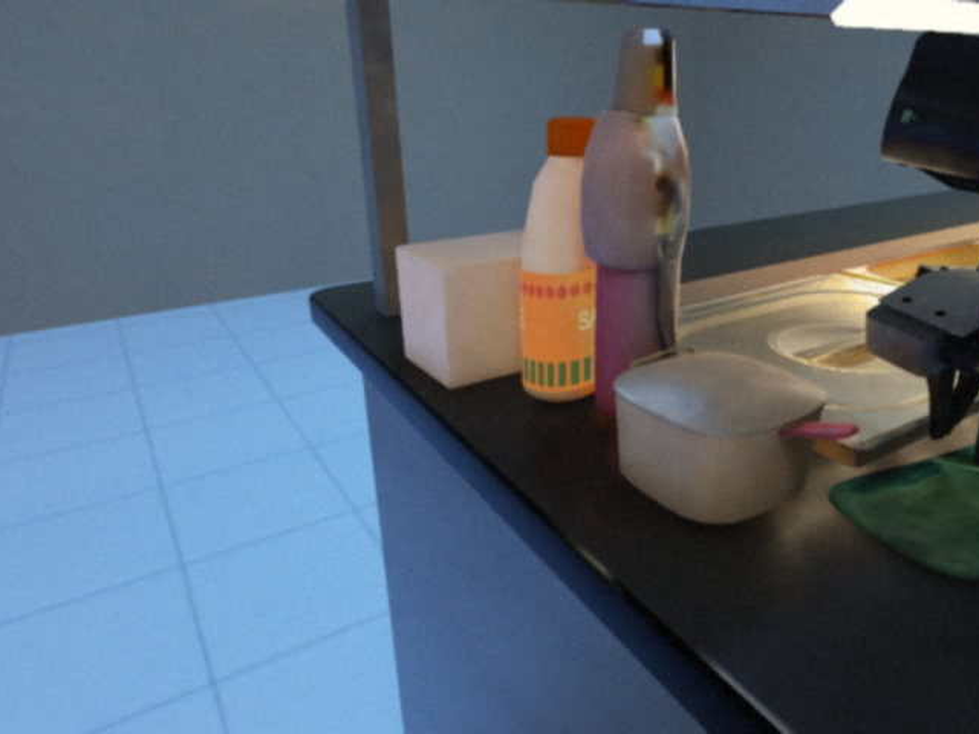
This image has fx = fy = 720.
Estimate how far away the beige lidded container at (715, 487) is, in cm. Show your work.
Actual span ≈ 10.8 cm
Edge pixels: (619, 455), (808, 470)
Apparent span = sqrt((808 - 619)^2 + (470 - 455)^2) = 190 px
Depth = focal length * actual span / apparent span = 720 * 10.8 / 190 = 40.9 cm
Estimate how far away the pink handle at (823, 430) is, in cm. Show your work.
Actual span ≈ 3.8 cm
Edge pixels: (783, 428), (858, 432)
Apparent span = sqrt((858 - 783)^2 + (432 - 428)^2) = 75 px
Depth = focal length * actual span / apparent span = 720 * 3.8 / 75 = 36.5 cm
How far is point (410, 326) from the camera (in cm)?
61.2
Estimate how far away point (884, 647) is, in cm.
31.3
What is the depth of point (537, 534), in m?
0.418
